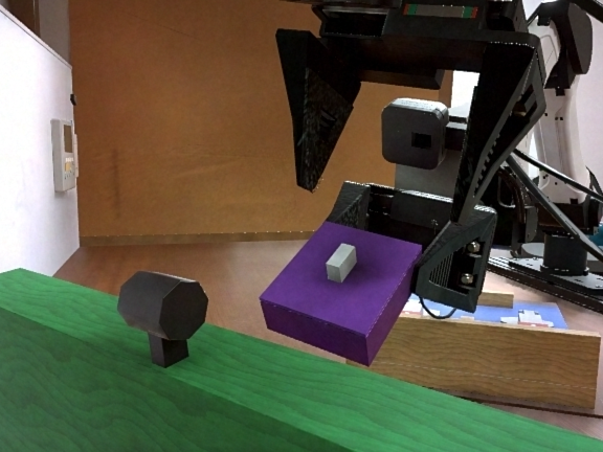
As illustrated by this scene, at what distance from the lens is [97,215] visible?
116.7 cm

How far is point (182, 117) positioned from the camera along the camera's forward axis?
117.4 centimetres

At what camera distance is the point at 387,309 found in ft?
0.876

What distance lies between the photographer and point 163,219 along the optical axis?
1199 millimetres

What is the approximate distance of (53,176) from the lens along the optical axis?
92.4 centimetres

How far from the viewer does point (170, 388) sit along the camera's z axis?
0.457 ft

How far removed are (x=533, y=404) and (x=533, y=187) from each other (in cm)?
20.9

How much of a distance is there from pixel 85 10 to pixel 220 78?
0.291m

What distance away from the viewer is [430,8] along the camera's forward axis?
0.235 meters

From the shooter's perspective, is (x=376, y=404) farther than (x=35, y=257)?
No

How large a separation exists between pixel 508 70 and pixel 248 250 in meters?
0.947

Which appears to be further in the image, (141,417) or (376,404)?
(141,417)

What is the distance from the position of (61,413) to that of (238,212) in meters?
1.054

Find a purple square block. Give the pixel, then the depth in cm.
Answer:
(348,310), 26.2 cm

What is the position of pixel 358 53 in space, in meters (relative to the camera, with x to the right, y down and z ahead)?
(0.032, -0.095, 0.294)

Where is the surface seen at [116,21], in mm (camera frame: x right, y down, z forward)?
(-377, -419, 1119)

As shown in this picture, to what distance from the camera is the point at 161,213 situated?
1.196 m

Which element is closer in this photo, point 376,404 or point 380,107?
point 376,404
